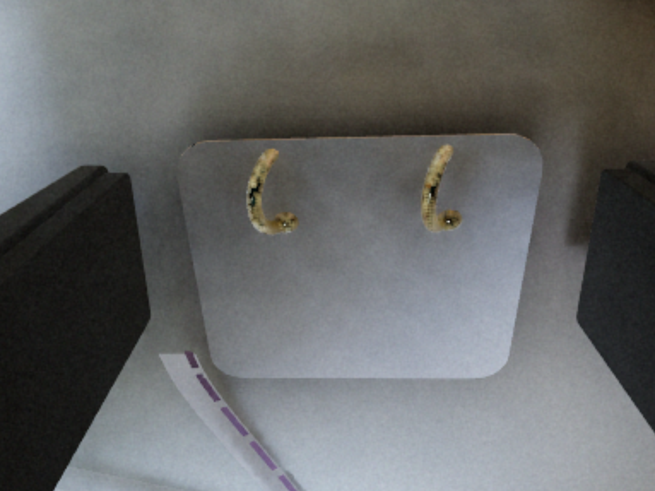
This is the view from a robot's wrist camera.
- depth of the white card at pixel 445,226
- 8 centimetres
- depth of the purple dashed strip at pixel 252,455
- 11 centimetres
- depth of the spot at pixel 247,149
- 8 centimetres
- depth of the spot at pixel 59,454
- 6 centimetres
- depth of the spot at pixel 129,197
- 7 centimetres
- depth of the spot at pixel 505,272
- 9 centimetres
